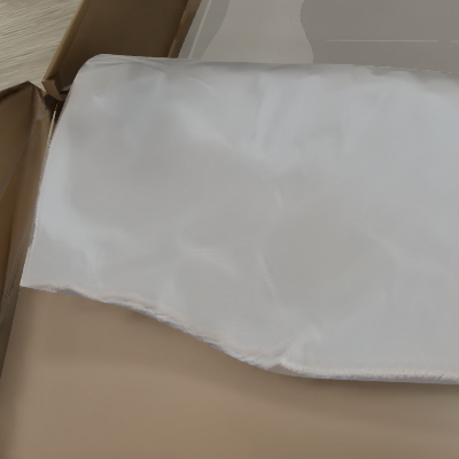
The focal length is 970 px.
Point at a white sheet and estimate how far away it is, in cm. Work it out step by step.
Location: (364, 178)
Edge pixels: (305, 377), (370, 65)
Span in pixels = √((370 − 305)² + (377 − 65)²) = 319 px
Real span ≈ 15.8 cm
Depth = focal length × real span ÷ span in pixels = 970 × 15.8 ÷ 319 = 48.0 cm
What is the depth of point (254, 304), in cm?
45.1
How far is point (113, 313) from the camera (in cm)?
48.9
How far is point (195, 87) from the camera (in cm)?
49.3
